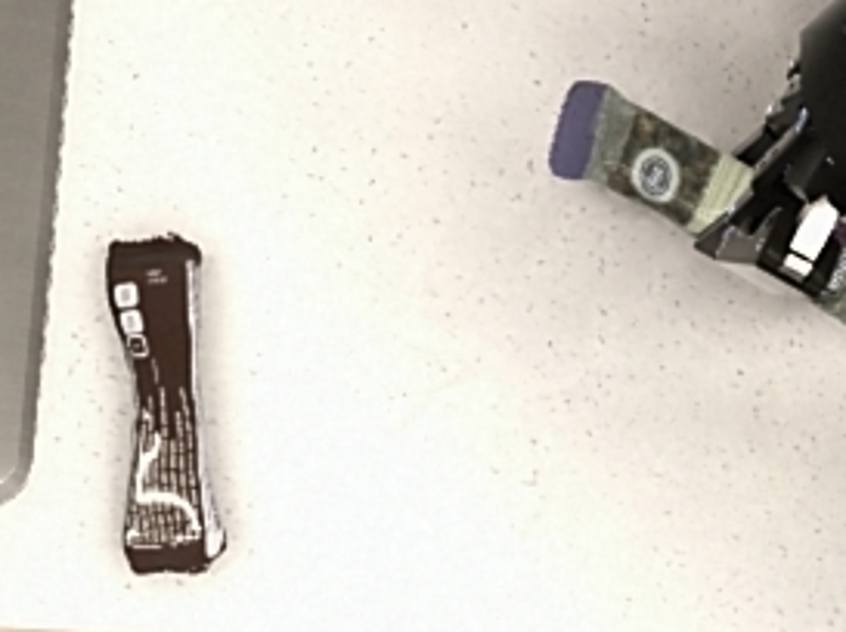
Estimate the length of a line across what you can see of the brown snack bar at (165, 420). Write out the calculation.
Real size ~ 12.7 cm
Endpoints: (154, 235), (175, 572)
Size in pixels = sqrt((175 - 154)**2 + (572 - 235)**2) = 338 px
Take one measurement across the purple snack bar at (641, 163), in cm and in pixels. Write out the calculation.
Real size ~ 3.6 cm
Endpoints: (623, 197), (667, 120)
Size in pixels = sqrt((667 - 623)**2 + (197 - 120)**2) = 89 px
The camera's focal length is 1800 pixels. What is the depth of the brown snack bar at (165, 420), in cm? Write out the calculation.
Depth = focal length * real size / size in pixels = 1800 * 12.7 / 338 = 67.6 cm
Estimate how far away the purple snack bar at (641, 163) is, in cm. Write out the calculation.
Depth = focal length * real size / size in pixels = 1800 * 3.6 / 89 = 72.8 cm
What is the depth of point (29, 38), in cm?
68.4
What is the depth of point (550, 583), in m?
0.72
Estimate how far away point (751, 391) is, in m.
0.78
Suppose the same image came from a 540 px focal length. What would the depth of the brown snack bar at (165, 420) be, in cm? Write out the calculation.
Depth = focal length * real size / size in pixels = 540 * 12.7 / 338 = 20.3 cm
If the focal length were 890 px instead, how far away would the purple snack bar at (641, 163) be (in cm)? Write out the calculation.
Depth = focal length * real size / size in pixels = 890 * 3.6 / 89 = 36.0 cm
